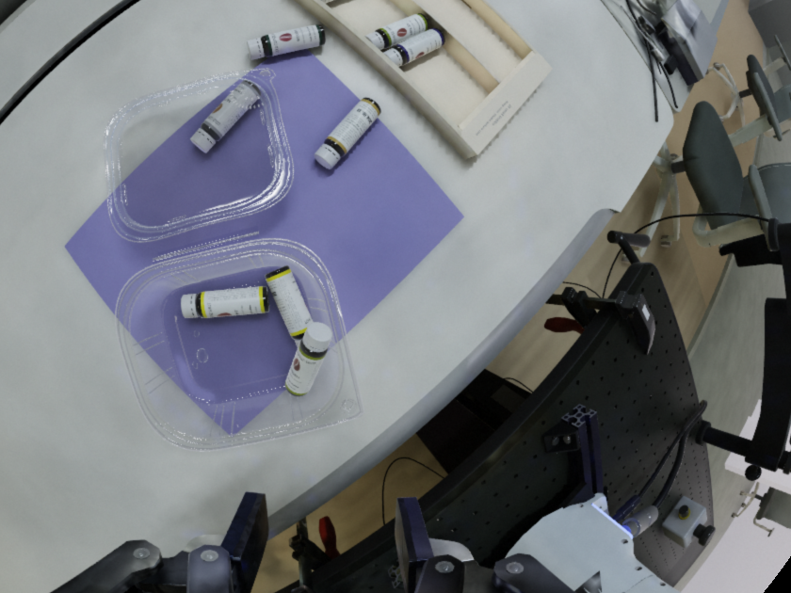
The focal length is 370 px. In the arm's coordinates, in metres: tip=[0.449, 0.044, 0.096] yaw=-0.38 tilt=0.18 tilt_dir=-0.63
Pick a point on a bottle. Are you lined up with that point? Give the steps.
Bottle: at (300, 372)
Going straight down, the gripper lands at: (304, 377)
Error right in the picture ≈ -0.003 m
Error up in the picture ≈ 0.005 m
Picture right, in the arm's axes = (cos(yaw), sin(yaw)) = (cos(-0.38), sin(-0.38)) = (0.929, -0.371)
Picture up, in the arm's axes = (-sin(yaw), cos(yaw)) = (0.371, 0.929)
Move = error right · picture right + error up · picture up = -0.003 · (0.929, -0.371) + 0.005 · (0.371, 0.929) = (-0.001, 0.006) m
New position = tip + move = (0.449, 0.044) + (-0.001, 0.006) = (0.448, 0.050) m
Length of the move = √((-0.001)² + 0.006²) = 0.006 m
Lined up (within 0.02 m)? 0.006 < 0.02, so yes
